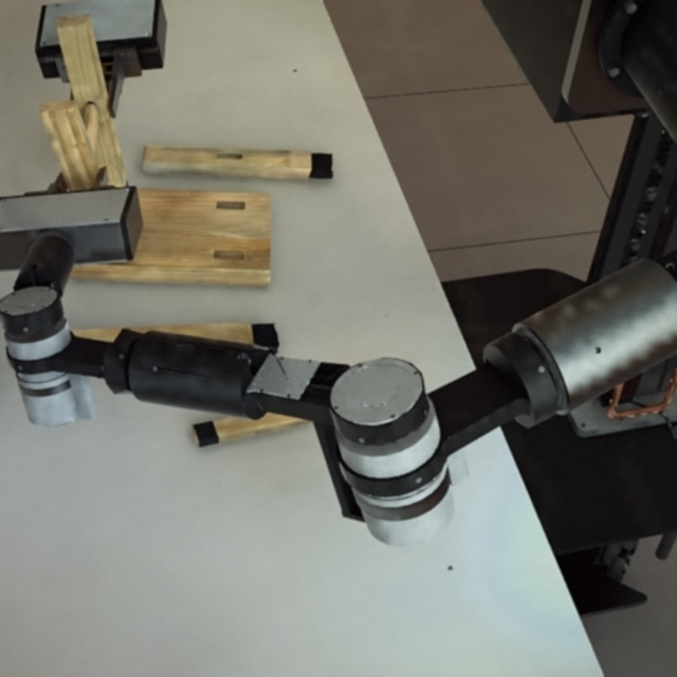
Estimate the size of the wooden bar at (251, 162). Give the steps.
True span ≈ 23.3 cm
Edges: (141, 158), (332, 165)
Apparent span = sqrt((332 - 141)^2 + (165 - 158)^2) = 191 px
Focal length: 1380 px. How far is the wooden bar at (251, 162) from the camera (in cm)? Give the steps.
Distance from the camera = focal length * true span / apparent span = 1380 * 23.3 / 191 = 168.3 cm
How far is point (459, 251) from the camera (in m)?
2.741
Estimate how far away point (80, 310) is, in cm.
153.8
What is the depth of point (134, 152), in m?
1.729
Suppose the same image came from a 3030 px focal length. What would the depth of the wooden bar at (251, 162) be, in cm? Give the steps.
Distance from the camera = focal length * true span / apparent span = 3030 * 23.3 / 191 = 369.6 cm
